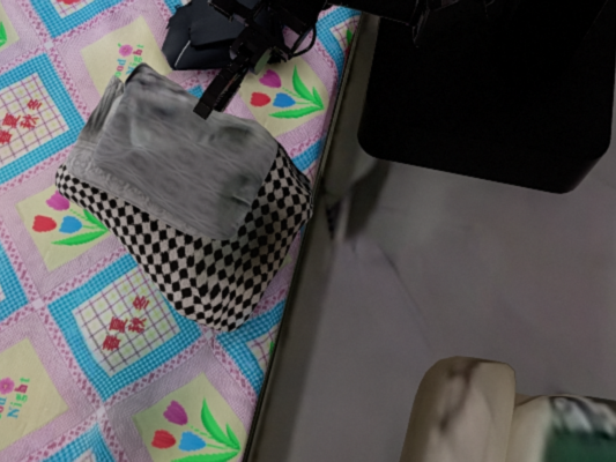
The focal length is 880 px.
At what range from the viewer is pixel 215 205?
4.950ft

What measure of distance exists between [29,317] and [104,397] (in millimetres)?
206

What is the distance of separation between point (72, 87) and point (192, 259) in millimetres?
495

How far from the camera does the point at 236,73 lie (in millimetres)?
1495

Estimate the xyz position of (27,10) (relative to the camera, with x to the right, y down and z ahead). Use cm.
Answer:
(-58.0, -45.5, 182.3)

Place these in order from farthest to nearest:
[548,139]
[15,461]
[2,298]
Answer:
[548,139] → [2,298] → [15,461]

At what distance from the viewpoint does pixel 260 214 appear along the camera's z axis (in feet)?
5.168

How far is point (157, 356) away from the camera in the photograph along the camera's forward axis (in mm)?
1573

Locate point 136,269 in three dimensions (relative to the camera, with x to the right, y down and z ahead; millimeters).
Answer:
(-316, 72, 1629)

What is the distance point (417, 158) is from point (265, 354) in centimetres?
90.9

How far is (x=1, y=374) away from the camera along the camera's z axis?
1553 mm

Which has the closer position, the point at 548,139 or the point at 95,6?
the point at 95,6

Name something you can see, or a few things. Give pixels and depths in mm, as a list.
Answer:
- grey folded garment (187, 183): 1499 mm

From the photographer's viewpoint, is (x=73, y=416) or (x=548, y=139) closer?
(x=73, y=416)

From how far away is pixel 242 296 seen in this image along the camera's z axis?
5.058 feet

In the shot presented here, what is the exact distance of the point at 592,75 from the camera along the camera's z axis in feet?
7.286

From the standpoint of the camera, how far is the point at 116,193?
4.870 feet

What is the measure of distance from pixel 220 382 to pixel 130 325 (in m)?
0.196
